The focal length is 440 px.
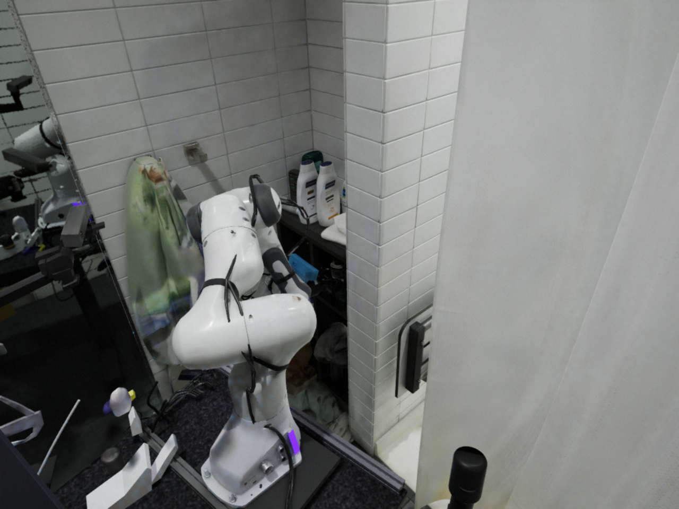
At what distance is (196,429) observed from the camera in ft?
3.427

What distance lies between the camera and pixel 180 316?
1.459 meters

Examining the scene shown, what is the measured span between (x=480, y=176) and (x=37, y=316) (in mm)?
1260

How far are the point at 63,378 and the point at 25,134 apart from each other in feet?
2.502

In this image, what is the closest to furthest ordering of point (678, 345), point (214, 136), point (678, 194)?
1. point (678, 194)
2. point (678, 345)
3. point (214, 136)

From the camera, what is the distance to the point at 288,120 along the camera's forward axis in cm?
156.6

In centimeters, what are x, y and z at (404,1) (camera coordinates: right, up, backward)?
(13.8, 53.6, -93.0)

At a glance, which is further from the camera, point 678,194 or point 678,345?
point 678,345

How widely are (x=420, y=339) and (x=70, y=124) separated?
3.823 feet

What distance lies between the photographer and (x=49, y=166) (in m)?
1.128

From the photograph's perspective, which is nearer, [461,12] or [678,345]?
[678,345]

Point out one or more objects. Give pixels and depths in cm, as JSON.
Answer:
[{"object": "white bottle", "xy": [330, 199], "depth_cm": 152.0}]

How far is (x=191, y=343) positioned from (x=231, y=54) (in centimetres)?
96.8

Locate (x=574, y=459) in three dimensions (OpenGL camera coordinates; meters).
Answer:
(0.530, -0.463, -0.990)

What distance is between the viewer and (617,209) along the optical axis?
85.8 cm

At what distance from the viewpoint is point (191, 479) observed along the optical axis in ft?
3.014

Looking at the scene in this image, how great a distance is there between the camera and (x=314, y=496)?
909 millimetres

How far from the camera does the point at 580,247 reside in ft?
3.140
